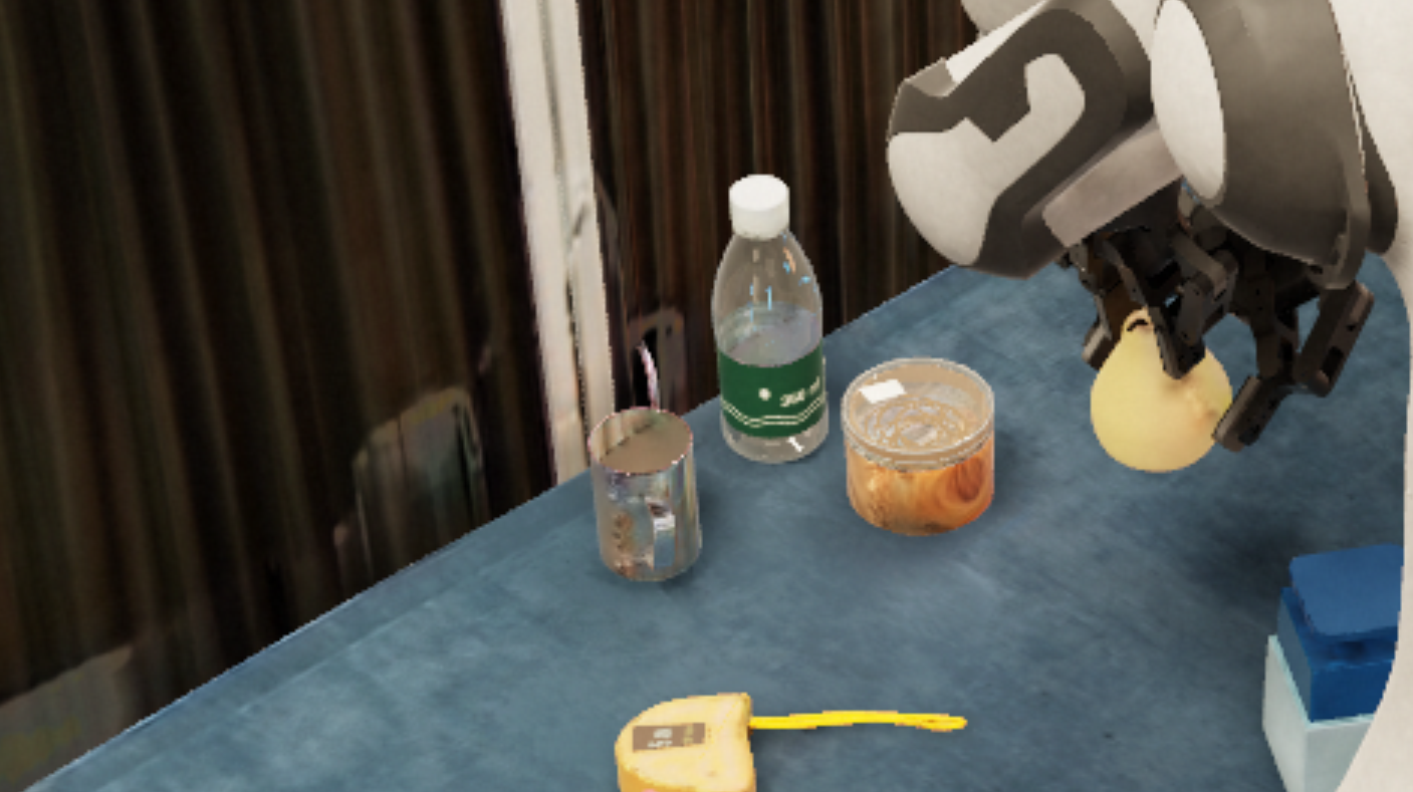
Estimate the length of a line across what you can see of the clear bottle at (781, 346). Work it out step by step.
Physical span ≈ 5.8 cm
Edges: (717, 350), (822, 344)
Span in pixels = √((822 − 717)² + (350 − 344)²) = 105 px
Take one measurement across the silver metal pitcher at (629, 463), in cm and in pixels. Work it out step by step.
Physical span ≈ 5.5 cm
Edges: (590, 467), (692, 458)
Span in pixels = √((692 − 590)² + (467 − 458)²) = 102 px
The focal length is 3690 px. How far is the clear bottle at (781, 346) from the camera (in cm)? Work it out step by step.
Depth = focal length × physical span / span in pixels = 3690 × 5.8 / 105 = 203.8 cm
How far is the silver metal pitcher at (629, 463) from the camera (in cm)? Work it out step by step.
Depth = focal length × physical span / span in pixels = 3690 × 5.5 / 102 = 199.0 cm
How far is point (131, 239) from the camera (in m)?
1.911
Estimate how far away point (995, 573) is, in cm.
200.0
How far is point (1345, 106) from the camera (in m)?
1.158
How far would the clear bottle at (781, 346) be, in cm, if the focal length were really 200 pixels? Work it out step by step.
Depth = focal length × physical span / span in pixels = 200 × 5.8 / 105 = 11.0 cm
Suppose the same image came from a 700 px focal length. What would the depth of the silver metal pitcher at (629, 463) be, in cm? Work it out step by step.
Depth = focal length × physical span / span in pixels = 700 × 5.5 / 102 = 37.7 cm
